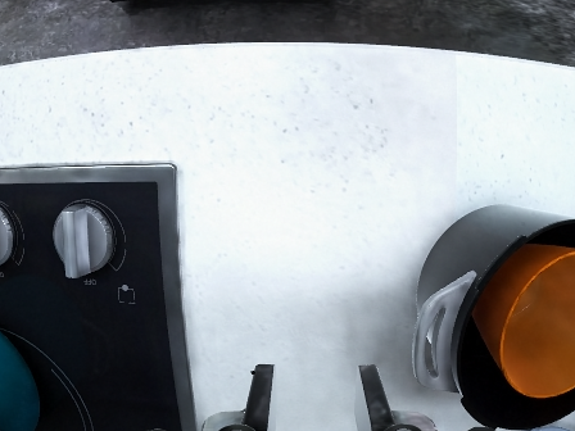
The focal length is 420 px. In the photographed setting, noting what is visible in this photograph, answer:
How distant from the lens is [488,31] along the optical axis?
1044mm

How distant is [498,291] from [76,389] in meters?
0.27

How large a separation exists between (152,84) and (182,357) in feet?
0.55

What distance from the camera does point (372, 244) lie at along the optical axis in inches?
9.57

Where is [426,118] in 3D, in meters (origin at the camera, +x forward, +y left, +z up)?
(0.231, -0.081, 0.056)

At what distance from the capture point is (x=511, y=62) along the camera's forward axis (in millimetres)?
225

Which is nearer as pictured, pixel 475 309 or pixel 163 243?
pixel 475 309

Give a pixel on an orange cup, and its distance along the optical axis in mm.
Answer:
(547,287), 227 mm

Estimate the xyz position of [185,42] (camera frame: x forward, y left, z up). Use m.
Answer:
(1.057, 0.280, 0.464)

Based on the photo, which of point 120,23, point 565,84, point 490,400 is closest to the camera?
point 490,400

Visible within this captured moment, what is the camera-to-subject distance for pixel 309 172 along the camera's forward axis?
23.6 centimetres

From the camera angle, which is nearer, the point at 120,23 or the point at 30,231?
the point at 30,231

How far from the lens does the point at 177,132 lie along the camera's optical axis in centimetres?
23.3

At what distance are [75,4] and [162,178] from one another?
1.15m

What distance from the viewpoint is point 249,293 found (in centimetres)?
24.8

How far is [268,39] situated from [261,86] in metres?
0.92

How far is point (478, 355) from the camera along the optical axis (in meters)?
0.25

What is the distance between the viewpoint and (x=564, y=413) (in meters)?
0.18
